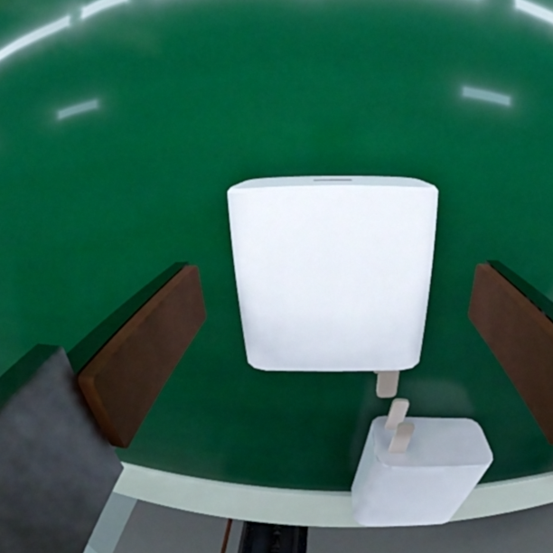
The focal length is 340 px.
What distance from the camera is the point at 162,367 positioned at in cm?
6.3

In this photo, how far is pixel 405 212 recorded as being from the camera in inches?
2.78

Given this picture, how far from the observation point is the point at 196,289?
0.083 metres

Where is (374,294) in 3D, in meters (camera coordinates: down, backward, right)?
(0.004, -0.079, 0.024)

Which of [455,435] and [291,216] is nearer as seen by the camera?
[291,216]

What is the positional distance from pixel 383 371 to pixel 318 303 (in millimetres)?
34

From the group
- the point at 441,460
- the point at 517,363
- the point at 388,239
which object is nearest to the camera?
the point at 517,363

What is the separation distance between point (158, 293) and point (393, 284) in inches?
2.11

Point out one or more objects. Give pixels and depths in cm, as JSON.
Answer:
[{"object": "white charger", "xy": [324, 295], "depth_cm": 8.1}]

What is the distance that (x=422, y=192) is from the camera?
0.069 metres

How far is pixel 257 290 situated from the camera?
0.273 feet

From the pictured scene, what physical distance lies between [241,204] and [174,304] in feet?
0.087

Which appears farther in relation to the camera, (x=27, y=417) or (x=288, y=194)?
(x=288, y=194)

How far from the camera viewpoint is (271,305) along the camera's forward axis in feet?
0.277

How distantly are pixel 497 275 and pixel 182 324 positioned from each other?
0.072m

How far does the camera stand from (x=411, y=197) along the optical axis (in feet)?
0.227

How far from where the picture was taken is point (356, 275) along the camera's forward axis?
78 mm

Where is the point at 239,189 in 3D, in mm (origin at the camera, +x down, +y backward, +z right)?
(-20, -76, -9)
